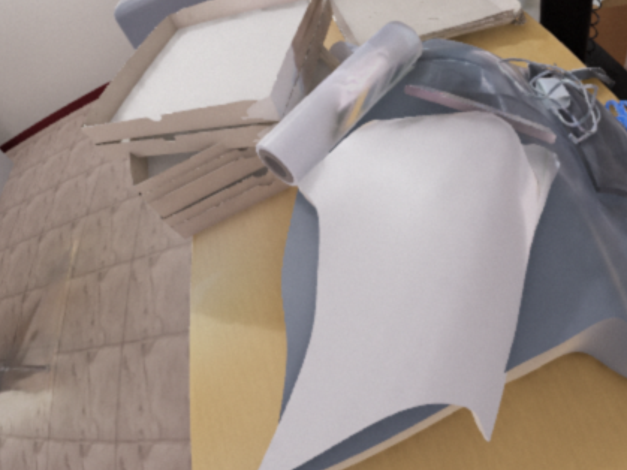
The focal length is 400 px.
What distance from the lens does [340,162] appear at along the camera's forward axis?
39.3 centimetres

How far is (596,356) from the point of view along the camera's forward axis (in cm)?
35.8

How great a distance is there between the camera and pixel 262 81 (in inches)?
20.25

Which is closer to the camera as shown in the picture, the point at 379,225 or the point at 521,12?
the point at 379,225

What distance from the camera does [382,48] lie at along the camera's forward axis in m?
0.438

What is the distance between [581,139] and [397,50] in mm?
268

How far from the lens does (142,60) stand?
653mm

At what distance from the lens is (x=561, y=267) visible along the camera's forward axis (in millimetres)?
312

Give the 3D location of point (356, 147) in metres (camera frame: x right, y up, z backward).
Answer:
(0.043, 0.086, -0.390)

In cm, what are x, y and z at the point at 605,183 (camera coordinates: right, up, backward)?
(36.1, 5.8, -40.5)

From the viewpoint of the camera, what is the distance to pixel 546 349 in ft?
0.927

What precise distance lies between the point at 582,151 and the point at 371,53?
0.299m

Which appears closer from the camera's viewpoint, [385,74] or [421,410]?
[421,410]

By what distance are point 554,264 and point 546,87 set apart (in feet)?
1.030

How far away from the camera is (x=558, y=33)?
86.5cm

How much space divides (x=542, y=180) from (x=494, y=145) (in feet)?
0.281
